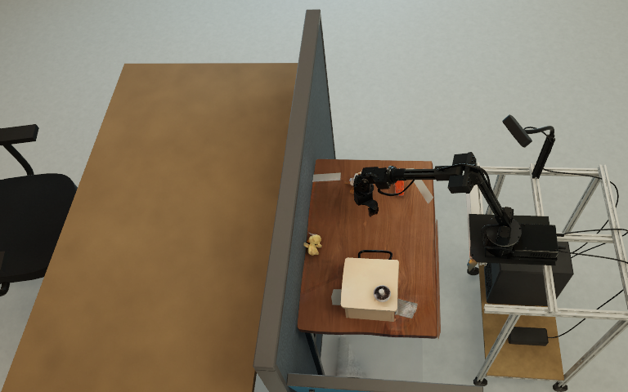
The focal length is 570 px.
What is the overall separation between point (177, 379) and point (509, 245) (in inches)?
40.15

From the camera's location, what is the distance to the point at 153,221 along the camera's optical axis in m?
1.943

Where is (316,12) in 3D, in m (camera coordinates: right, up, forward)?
(0.007, 0.631, 1.949)

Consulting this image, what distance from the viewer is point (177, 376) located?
164.6 centimetres

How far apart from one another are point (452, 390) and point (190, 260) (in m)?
0.907

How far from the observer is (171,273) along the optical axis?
1829 millimetres

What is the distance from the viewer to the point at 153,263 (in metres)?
1.855

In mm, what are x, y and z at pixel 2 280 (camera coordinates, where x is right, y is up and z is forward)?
(-1206, -327, 2192)

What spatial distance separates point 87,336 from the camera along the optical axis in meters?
1.739

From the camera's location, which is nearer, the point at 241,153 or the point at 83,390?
the point at 83,390

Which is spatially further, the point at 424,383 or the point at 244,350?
the point at 244,350

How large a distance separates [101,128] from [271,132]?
673 millimetres

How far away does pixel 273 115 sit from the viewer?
84.71 inches

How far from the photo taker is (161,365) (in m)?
1.668

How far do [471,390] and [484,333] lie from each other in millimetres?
817

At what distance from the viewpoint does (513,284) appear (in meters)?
2.079
